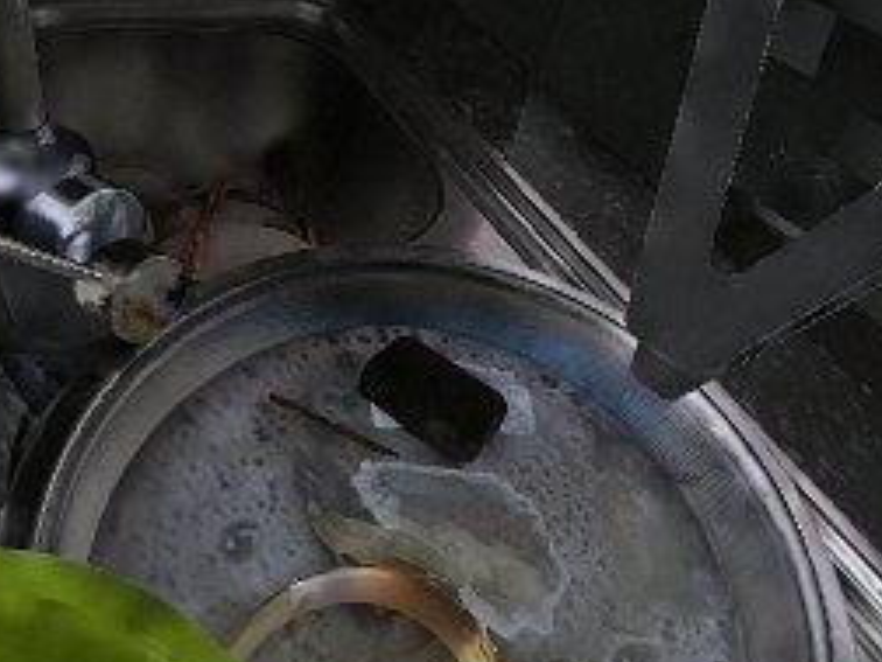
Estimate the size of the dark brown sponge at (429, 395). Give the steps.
Physical size ≈ 7.7 cm
Opposite edges: (374, 357), (489, 437)
Size in the image = √((489 - 374)² + (437 - 357)²) = 140 px
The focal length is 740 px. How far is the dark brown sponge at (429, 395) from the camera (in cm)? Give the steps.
Distance = focal length · physical size / size in the image = 740 · 7.7 / 140 = 40.7 cm
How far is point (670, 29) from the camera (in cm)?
122.4
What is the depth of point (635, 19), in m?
1.159
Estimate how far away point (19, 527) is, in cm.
26.6
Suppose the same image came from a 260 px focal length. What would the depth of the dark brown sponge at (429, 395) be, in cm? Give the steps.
Distance = focal length · physical size / size in the image = 260 · 7.7 / 140 = 14.3 cm
